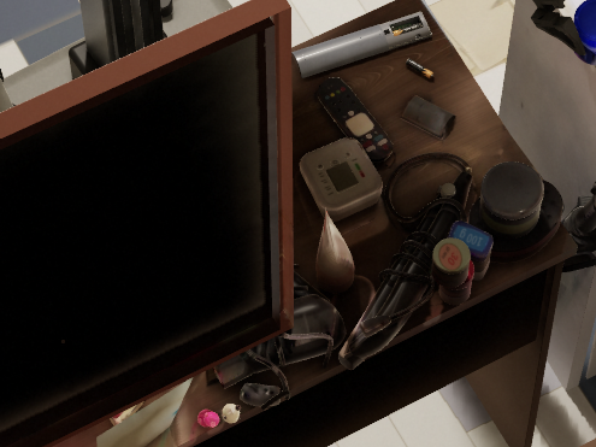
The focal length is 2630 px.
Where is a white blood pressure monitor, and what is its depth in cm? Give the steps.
Location: (346, 162)
Edges: (326, 146), (358, 211)
Span in the image = √((358 - 326)² + (211 - 146)²) = 72 px
Actual span ≈ 10.8 cm
Depth = focal length × actual span / span in the image = 2630 × 10.8 / 72 = 394.5 cm
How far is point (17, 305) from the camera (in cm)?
301.3
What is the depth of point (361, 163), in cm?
372.4
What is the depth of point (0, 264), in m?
2.92
